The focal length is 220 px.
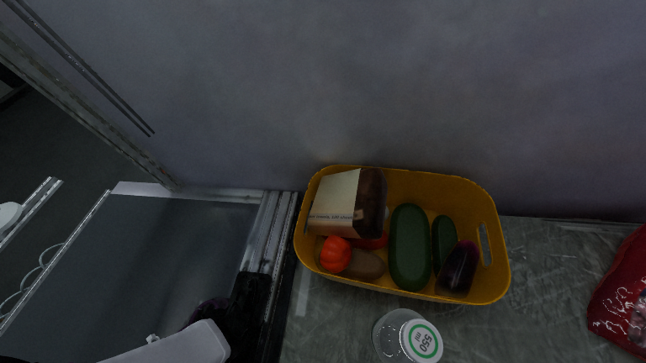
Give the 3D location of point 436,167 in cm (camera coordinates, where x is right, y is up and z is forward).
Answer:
(21.0, 2.6, 40.8)

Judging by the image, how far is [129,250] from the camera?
511 mm

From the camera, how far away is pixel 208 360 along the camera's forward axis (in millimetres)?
223

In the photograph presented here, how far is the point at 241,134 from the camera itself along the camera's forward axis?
0.403m

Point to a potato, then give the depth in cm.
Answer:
(365, 266), 39.8 cm

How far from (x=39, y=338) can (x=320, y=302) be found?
54.9 centimetres

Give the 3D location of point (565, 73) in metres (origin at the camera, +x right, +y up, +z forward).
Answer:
(0.272, 0.121, 0.248)

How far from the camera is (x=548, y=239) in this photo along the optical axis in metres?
0.428

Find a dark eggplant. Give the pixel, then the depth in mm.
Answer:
[452,270], 337 mm

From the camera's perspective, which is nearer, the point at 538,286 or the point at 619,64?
the point at 619,64

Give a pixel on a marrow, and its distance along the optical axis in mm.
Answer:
[405, 251], 405 mm

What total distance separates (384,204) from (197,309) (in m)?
0.405

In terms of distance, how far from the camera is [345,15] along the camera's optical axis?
23.0cm

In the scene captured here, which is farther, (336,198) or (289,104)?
(336,198)

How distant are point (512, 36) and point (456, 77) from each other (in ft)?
0.189

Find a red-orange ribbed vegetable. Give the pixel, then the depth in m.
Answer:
(340, 260), 0.373 m

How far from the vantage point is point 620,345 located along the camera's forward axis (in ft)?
1.073

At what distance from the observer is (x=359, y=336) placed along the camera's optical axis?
37.6 cm

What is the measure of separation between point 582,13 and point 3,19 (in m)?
0.655

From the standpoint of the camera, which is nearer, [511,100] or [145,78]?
[511,100]

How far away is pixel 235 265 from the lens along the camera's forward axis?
0.465 m
